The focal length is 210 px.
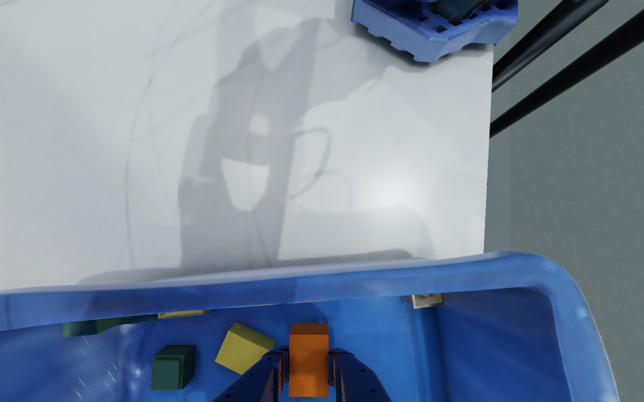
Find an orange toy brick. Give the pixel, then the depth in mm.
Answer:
[302,354], 85 mm

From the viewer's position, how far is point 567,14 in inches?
4.42

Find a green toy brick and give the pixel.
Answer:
(164, 364)

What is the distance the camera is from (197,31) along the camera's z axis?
0.137 metres

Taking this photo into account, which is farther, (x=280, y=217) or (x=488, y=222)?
(x=488, y=222)

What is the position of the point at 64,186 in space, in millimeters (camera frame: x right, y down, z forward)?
(-156, -9, 128)

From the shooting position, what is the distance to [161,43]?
13.6 centimetres

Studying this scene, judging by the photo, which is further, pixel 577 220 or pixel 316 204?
pixel 577 220

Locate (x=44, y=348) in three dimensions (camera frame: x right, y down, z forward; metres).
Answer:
(-0.114, 0.061, 0.087)

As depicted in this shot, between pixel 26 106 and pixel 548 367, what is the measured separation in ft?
0.921

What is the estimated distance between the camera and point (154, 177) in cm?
12.7

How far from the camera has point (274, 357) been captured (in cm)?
7.9

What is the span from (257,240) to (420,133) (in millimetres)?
115

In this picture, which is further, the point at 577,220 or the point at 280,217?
the point at 577,220

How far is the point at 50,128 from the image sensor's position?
13.2cm

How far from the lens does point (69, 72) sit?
0.445ft

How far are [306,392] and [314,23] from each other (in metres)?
0.197

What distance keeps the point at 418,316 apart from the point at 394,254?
1.37 inches

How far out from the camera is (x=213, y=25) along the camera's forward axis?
13.7 cm
